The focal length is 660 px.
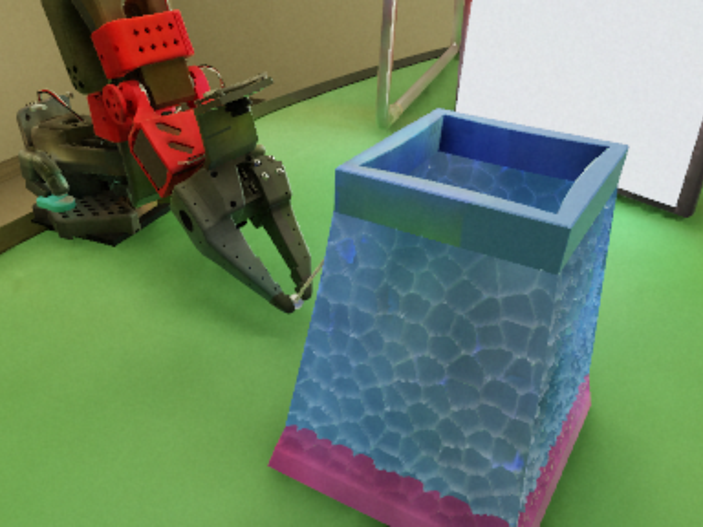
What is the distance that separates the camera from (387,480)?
0.977 ft

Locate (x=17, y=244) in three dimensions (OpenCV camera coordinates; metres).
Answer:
(-0.245, -0.014, 0.489)

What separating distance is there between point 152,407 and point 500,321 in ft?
0.691

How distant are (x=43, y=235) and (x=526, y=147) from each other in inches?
14.79

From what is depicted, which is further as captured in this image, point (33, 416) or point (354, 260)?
point (33, 416)

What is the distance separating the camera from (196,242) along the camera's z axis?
16.04 inches

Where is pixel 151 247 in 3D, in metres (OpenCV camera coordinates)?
(-0.148, -0.011, 0.491)

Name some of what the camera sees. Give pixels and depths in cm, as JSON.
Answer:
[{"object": "blue basket", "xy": [389, 434], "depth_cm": 28.9}]

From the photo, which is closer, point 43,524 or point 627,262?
point 43,524

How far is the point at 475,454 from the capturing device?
0.878 feet

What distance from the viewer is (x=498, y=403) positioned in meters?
0.251

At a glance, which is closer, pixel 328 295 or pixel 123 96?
pixel 328 295

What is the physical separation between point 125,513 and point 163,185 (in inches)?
7.53

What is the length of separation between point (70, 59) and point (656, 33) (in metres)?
0.442

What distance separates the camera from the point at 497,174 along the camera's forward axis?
0.309m

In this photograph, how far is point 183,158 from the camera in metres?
0.399

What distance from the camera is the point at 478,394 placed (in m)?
0.257

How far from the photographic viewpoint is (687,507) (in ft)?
1.012
